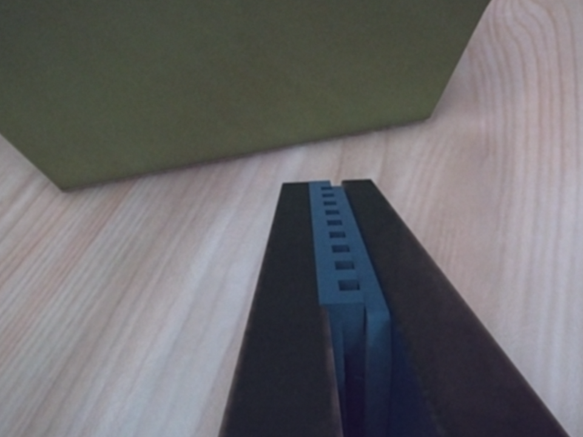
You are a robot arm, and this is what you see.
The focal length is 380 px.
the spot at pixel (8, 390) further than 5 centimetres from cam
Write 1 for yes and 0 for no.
1
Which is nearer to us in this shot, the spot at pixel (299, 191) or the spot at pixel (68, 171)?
spot at pixel (299, 191)
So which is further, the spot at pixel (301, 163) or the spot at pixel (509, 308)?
spot at pixel (301, 163)
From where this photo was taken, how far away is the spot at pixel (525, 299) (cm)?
11.1
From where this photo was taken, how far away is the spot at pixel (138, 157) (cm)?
12.9
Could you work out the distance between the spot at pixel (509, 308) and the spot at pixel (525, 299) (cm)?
0.6
